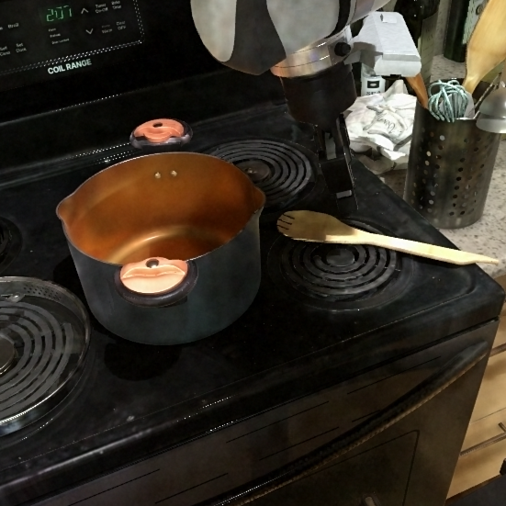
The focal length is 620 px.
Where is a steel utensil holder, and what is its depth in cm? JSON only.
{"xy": [445, 183], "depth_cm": 85.5}
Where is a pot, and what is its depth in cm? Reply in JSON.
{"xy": [180, 263], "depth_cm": 59.7}
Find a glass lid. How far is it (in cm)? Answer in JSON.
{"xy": [34, 338], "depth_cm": 67.6}
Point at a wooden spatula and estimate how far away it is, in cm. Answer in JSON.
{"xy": [485, 46], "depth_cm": 82.1}
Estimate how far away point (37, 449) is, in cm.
63.0
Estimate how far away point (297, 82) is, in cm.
63.0
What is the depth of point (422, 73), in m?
1.156
